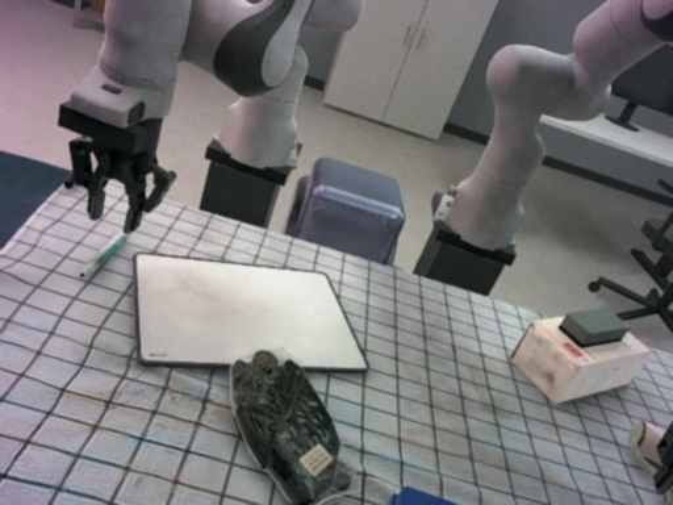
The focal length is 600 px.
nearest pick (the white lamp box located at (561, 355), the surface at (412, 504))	the surface at (412, 504)
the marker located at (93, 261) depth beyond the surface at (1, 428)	229 mm
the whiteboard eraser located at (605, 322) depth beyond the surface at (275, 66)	225 mm
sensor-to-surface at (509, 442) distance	779 mm
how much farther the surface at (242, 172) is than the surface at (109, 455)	641 mm
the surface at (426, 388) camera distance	817 mm
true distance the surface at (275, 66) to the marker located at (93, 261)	351 mm
